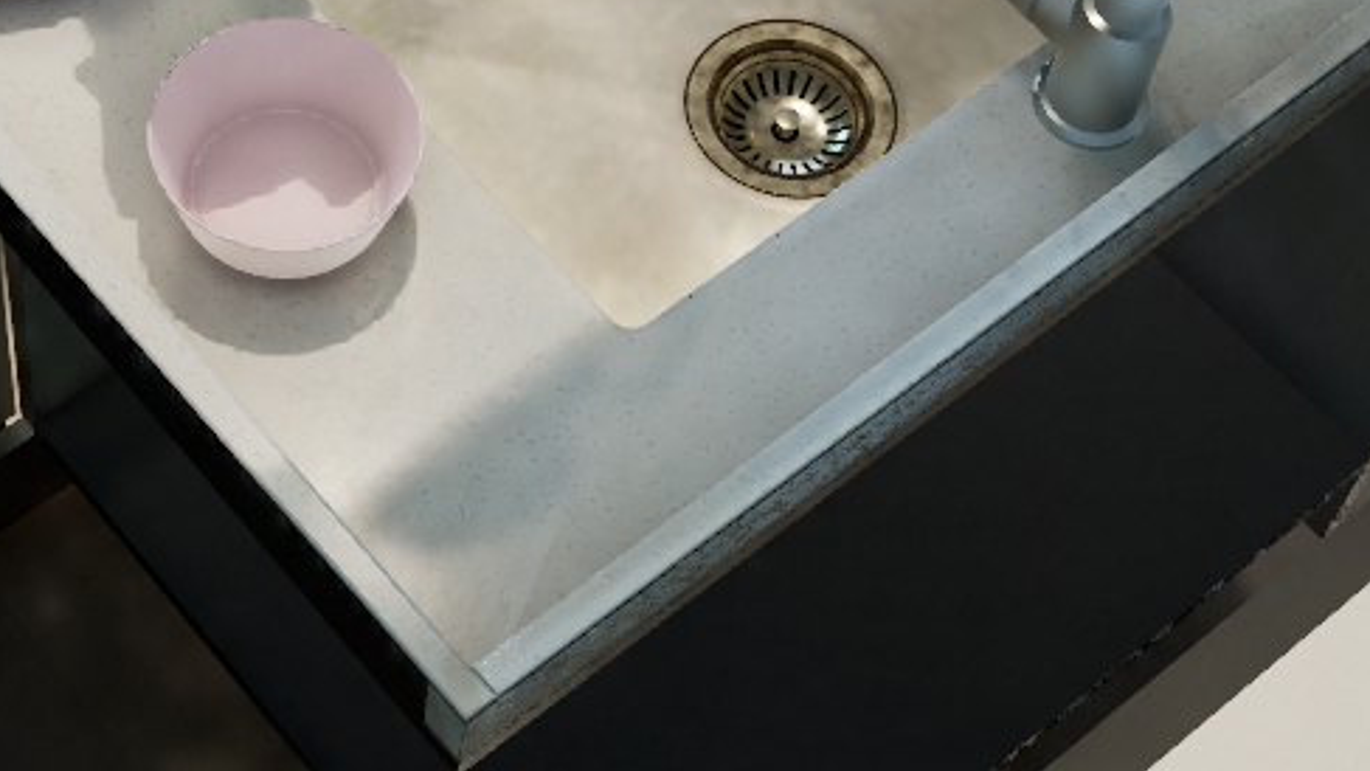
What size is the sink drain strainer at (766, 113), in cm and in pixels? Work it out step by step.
Real span ≈ 7.7 cm
Endpoints: (715, 113), (862, 113)
Apparent span = 862 - 715 = 147 px
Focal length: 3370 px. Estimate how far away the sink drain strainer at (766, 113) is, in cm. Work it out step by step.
Distance = focal length · real span / apparent span = 3370 · 7.7 / 147 = 176.5 cm
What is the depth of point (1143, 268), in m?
2.326
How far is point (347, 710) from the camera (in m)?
2.121
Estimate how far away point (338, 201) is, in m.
1.462
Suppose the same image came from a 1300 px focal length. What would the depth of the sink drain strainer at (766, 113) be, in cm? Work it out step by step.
Distance = focal length · real span / apparent span = 1300 · 7.7 / 147 = 68.1 cm
